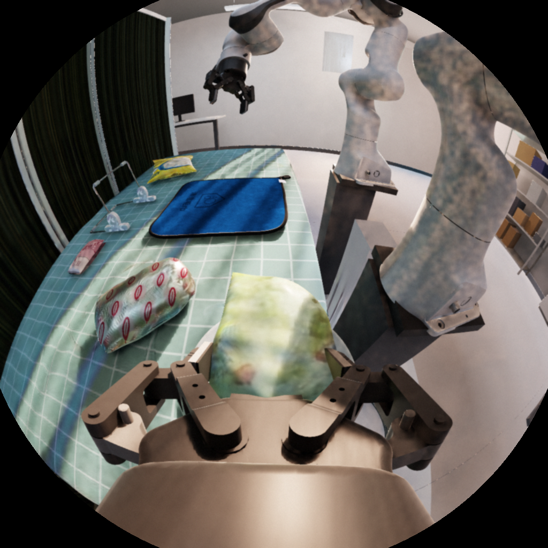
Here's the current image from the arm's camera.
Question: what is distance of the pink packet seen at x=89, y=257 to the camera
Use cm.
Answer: 30.5

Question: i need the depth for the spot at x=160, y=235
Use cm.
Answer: 36.1

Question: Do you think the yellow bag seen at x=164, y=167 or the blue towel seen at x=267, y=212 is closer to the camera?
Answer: blue towel

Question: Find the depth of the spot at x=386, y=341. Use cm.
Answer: 27.9

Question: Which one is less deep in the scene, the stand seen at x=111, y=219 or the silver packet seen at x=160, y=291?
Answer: silver packet

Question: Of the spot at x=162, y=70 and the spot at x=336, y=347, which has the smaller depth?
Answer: spot at x=336, y=347

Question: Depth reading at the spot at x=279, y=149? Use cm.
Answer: 86.2

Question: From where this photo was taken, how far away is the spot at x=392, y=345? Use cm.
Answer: 29.0

